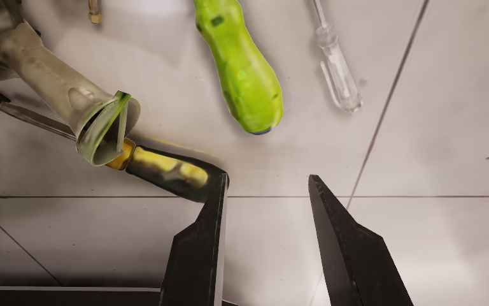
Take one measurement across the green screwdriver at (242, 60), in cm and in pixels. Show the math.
Physical span ≈ 3.1 cm
Endpoints: (217, 72), (260, 53)
Span in the image = √((260 − 217)² + (72 − 53)²) = 47 px
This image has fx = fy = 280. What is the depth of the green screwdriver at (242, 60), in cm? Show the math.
Distance = focal length × physical span ÷ span in the image = 280 × 3.1 ÷ 47 = 18.5 cm
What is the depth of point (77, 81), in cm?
14.2
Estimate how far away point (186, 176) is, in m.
0.24
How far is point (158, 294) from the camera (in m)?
0.33
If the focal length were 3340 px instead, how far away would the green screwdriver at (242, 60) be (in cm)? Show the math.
Distance = focal length × physical span ÷ span in the image = 3340 × 3.1 ÷ 47 = 220.3 cm
